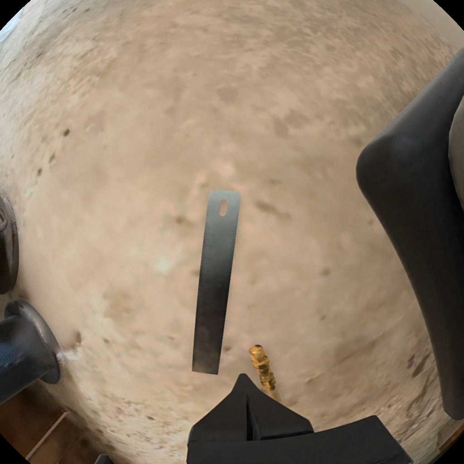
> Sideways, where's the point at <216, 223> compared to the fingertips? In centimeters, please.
Left: 2 cm.
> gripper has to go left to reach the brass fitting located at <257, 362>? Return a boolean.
False
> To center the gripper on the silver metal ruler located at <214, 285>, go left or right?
Left.
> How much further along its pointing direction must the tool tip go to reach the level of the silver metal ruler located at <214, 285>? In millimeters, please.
66 mm.
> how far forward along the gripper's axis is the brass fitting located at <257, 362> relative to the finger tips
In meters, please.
0.06 m.
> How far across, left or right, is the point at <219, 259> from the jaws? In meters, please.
Left: 0.02 m.
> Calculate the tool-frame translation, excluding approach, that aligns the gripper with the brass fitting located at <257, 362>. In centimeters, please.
Right: 2 cm, down: 3 cm.
